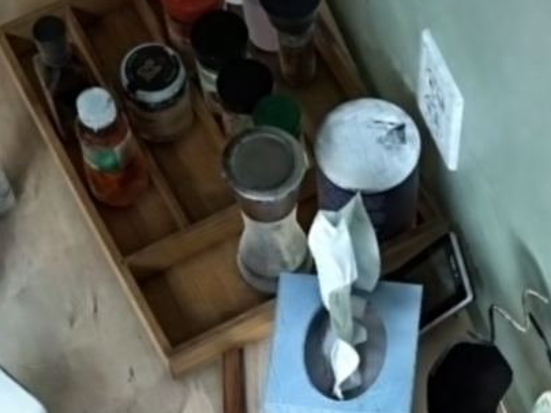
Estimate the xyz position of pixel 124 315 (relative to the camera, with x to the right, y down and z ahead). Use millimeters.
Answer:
(-129, 94, 1421)

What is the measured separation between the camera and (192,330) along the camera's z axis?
1402 mm

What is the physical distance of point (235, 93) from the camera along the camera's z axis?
138.2 centimetres

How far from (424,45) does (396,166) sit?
0.12 m

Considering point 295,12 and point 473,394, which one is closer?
point 473,394

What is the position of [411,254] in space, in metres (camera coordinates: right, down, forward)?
(0.118, 0.042, 1.414)

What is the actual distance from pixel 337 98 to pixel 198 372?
0.29 m

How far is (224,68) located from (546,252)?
38.5cm

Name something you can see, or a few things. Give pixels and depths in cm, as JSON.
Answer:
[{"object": "black utensil", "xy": [458, 379], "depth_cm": 112.4}]

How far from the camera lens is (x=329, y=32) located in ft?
4.84

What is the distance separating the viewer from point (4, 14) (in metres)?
1.56

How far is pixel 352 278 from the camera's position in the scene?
1.18 meters

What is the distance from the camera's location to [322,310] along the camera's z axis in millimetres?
1303

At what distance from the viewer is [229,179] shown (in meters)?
1.25

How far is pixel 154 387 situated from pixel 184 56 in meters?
0.30

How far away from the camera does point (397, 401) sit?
4.045ft
